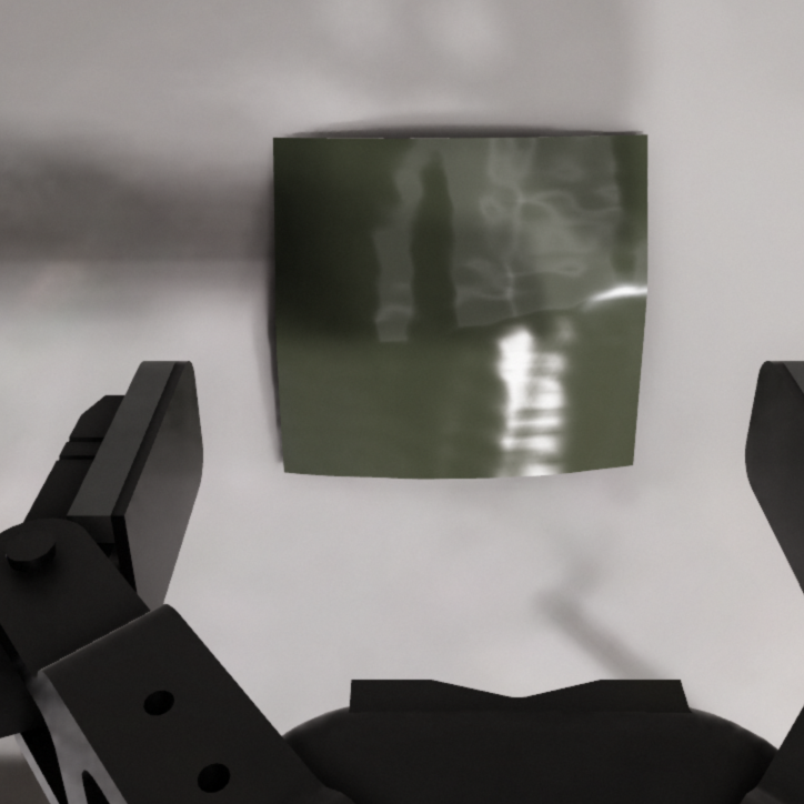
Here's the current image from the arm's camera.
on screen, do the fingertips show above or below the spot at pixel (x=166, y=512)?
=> above
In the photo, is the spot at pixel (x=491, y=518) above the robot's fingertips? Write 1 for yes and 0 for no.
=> 0
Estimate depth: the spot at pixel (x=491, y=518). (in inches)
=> 8.0
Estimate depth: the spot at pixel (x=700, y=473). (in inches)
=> 7.9
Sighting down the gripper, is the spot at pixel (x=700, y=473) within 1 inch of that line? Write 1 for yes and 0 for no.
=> 0
